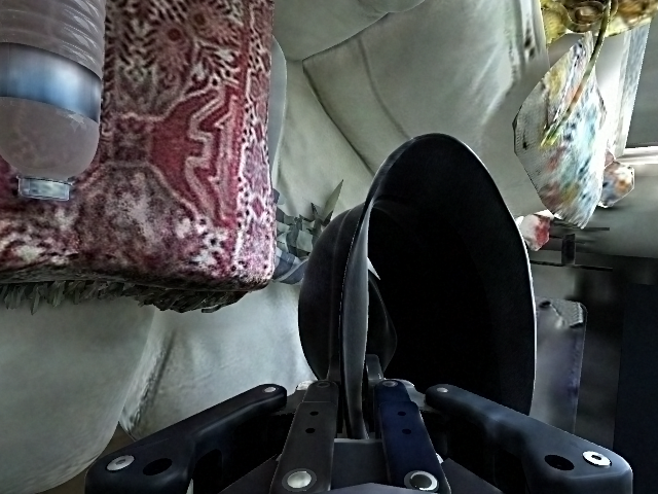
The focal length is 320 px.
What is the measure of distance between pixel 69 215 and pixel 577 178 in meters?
0.868

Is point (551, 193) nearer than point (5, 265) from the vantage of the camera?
No

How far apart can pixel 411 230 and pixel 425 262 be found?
0.043m

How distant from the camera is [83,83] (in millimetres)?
255

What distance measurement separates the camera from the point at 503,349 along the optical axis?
0.827 feet

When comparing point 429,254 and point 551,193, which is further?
point 551,193

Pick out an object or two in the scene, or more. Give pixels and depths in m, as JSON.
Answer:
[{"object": "plastic bottle", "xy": [51, 40], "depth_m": 0.239}]

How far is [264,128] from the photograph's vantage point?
363mm

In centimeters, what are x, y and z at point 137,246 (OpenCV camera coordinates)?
(-16.4, 0.0, 28.9)

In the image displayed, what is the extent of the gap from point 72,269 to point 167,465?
0.936 feet

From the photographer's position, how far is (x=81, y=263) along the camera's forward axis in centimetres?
29.5

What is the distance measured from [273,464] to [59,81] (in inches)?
11.62

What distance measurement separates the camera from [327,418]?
0.297 feet

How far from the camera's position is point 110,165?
0.298 metres

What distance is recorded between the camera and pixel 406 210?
20.1 cm

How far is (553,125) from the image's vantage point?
1.589ft

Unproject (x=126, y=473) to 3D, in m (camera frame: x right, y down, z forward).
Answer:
(-0.046, 0.052, 0.076)
